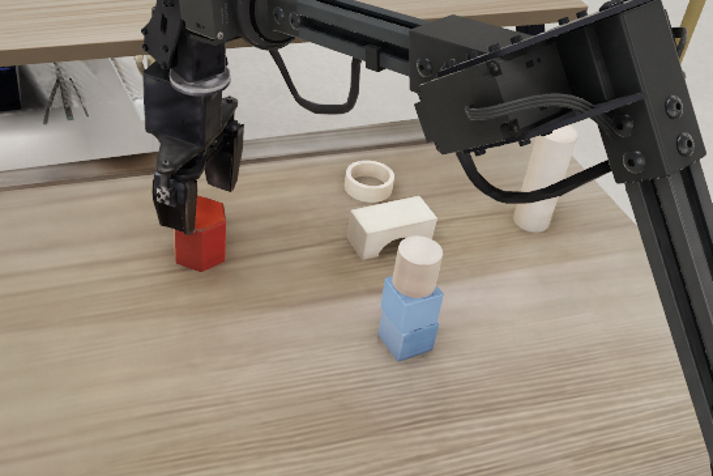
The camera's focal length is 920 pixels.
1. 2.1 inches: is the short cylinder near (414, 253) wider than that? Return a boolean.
false
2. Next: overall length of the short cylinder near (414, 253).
1.6 inches
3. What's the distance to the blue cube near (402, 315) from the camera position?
23.6 inches
